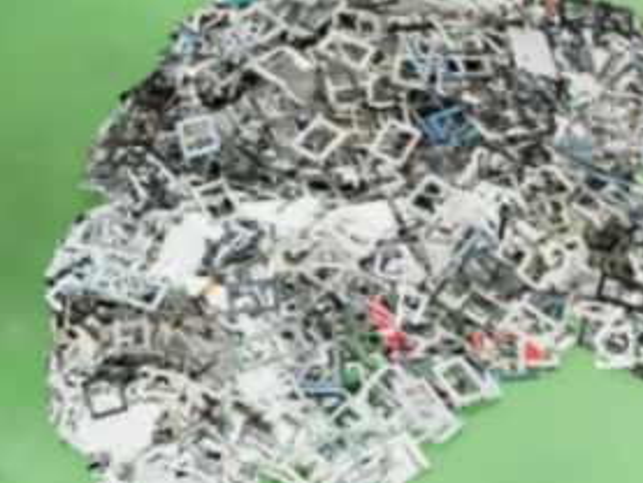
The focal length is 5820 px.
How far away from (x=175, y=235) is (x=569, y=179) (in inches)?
6.18

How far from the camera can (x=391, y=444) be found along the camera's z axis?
2.121m

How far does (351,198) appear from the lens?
2.185m

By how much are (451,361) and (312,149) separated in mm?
106

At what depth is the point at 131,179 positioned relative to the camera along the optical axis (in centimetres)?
219.1

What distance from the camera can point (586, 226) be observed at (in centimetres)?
220.0

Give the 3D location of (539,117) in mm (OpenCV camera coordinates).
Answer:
(84, -48, 2237)

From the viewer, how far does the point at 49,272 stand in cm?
216.1

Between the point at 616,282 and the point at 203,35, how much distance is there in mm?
188

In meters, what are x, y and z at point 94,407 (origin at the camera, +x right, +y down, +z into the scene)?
(-0.083, 0.060, 2.119)

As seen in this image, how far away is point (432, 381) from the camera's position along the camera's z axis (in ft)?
7.050

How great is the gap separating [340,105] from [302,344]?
12.1cm

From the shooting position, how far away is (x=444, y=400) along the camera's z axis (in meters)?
2.141

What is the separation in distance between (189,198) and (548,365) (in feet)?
0.486

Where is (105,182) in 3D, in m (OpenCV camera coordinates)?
(-0.081, -0.022, 2.190)

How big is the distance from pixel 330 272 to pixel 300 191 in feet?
0.135

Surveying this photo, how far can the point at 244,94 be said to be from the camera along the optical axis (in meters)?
2.204

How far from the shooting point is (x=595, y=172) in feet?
7.304
